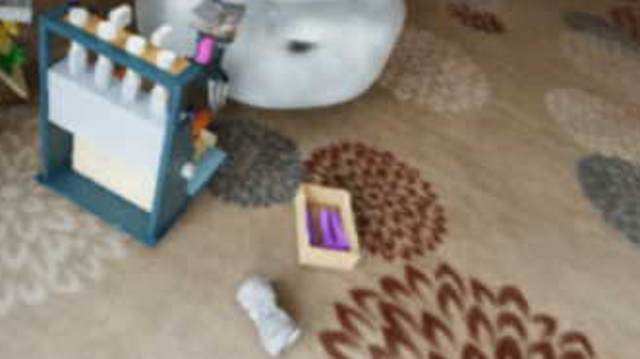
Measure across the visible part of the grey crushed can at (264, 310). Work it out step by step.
True size ≈ 11.2 cm
Endpoints: (245, 281), (288, 346)
Size in pixels = √((288 - 245)² + (346 - 281)²) = 78 px
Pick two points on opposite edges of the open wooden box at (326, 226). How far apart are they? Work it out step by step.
True size ≈ 10.8 cm
Endpoints: (298, 226), (355, 226)
Size in pixels = 355 - 298 = 57 px
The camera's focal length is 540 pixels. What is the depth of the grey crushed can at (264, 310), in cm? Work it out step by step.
Distance from the camera = focal length · true size / size in pixels = 540 · 11.2 / 78 = 77.5 cm
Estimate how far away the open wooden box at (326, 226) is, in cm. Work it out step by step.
Distance from the camera = focal length · true size / size in pixels = 540 · 10.8 / 57 = 102.3 cm
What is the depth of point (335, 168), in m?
1.142
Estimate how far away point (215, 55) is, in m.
0.929
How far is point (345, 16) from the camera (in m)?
1.114
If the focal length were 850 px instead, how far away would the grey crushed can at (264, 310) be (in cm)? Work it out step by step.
Distance from the camera = focal length · true size / size in pixels = 850 · 11.2 / 78 = 122.1 cm
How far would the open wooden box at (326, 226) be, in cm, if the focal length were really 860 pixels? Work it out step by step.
Distance from the camera = focal length · true size / size in pixels = 860 · 10.8 / 57 = 162.9 cm
